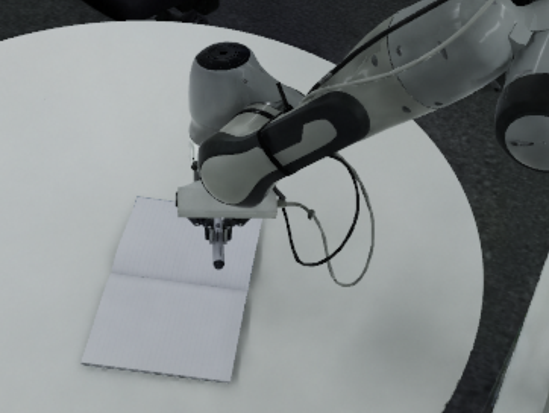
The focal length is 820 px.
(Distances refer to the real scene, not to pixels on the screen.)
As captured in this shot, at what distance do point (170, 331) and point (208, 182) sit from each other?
14.64 inches

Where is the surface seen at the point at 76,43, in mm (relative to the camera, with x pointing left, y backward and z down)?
(411, -1777, -340)

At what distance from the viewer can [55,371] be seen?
4.060 ft

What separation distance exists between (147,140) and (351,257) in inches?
18.19

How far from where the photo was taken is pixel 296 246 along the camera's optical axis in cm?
142.4

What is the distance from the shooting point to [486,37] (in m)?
0.77

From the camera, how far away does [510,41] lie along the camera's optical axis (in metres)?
0.78

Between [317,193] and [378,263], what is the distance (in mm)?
191

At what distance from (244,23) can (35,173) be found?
68.89 inches

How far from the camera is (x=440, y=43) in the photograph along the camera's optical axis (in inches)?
30.99

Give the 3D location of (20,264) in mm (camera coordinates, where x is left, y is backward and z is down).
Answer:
(412, -1371, 97)

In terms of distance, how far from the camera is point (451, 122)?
9.195 ft

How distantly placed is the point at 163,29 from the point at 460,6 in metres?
1.15

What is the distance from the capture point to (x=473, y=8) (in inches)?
30.25

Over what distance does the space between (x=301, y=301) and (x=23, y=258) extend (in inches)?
18.13

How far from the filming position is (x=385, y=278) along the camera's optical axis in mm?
1385

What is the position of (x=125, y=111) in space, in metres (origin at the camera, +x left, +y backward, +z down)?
(0.289, -1.639, -0.184)

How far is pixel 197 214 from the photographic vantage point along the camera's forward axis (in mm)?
1109
